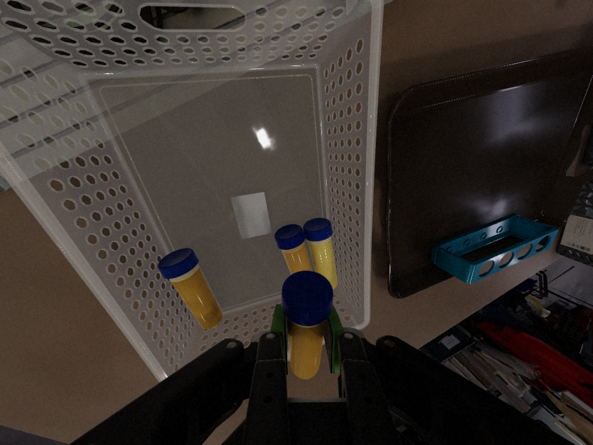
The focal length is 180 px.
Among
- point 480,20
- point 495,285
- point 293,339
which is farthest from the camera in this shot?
point 495,285

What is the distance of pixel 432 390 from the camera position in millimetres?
68

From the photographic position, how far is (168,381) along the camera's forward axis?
2.64 inches

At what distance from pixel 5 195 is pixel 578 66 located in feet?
2.157

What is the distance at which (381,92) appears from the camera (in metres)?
0.199

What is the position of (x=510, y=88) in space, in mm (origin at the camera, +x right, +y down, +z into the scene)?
(276, -172, 236)

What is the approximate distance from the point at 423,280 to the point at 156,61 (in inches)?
19.93

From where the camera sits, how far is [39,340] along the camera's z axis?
0.645 feet

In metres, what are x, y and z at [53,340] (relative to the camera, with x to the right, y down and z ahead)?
(-0.267, 0.129, 0.201)

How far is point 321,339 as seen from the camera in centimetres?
13.3

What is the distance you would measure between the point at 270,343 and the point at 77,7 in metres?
0.401

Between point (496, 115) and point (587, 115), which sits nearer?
point (496, 115)

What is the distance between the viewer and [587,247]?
14.97 inches

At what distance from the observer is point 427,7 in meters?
0.181

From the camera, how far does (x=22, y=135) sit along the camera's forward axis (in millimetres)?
230

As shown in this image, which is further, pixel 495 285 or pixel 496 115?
pixel 495 285

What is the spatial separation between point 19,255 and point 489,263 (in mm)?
688
